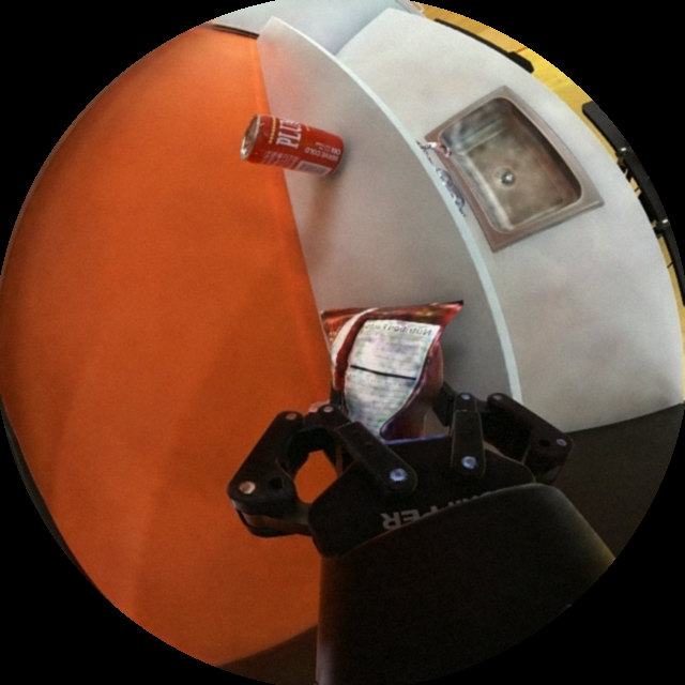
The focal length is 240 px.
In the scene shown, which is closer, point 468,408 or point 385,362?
point 468,408

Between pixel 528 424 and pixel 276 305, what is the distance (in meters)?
0.259

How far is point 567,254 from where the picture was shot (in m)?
0.368

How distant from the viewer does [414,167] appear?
0.155 metres

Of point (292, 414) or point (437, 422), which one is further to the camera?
point (437, 422)

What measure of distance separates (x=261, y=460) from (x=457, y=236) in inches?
6.90

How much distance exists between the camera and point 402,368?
0.405 ft

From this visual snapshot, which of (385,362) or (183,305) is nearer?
(385,362)

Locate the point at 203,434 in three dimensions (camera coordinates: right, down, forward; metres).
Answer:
(-0.129, 0.085, 0.186)

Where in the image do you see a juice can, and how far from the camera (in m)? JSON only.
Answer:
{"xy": [288, 148], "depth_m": 0.176}

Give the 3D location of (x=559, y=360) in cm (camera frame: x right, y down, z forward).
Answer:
(54.1, 4.4, 42.7)

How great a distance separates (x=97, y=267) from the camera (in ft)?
0.472

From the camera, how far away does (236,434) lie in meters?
0.205

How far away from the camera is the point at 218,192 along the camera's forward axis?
248mm

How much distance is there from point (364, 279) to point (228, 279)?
147 millimetres

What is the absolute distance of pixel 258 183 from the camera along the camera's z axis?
0.291 metres

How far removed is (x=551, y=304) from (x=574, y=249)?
6.08 inches

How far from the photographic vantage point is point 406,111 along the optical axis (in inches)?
22.87
